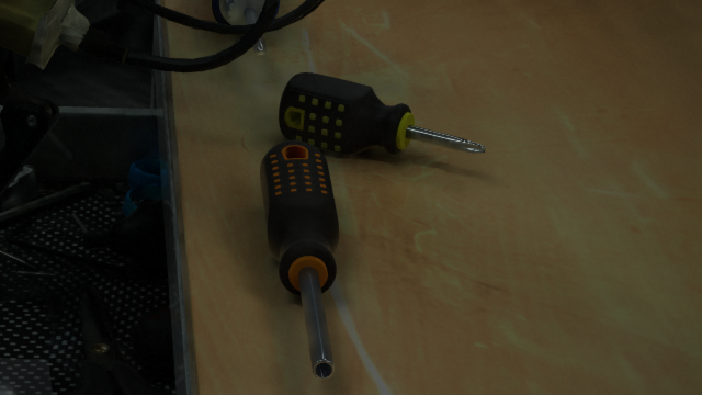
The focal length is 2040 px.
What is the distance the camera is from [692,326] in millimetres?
797

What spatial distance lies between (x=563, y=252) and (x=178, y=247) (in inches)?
6.45

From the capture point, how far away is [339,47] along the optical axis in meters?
1.057

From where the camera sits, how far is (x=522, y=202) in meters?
0.894

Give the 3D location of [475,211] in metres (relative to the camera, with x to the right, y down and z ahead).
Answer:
(0.054, 0.006, 0.881)

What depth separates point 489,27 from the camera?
1105 millimetres

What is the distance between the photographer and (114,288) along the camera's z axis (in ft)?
3.470

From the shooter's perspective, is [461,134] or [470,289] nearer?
[470,289]

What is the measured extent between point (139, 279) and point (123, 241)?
0.077 ft

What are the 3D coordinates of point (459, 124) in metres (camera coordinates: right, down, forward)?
(0.052, -0.035, 0.972)

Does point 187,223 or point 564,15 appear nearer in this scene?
point 187,223

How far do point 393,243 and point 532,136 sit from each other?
0.482 ft

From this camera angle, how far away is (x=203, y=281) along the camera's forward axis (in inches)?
31.44

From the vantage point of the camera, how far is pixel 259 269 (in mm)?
812

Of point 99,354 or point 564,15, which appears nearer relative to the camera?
point 99,354

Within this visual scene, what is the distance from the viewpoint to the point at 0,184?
997 millimetres

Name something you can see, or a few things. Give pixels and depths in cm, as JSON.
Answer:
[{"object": "orange black dotted screwdriver", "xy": [313, 235], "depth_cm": 78.8}]

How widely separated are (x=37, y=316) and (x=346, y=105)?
0.707ft
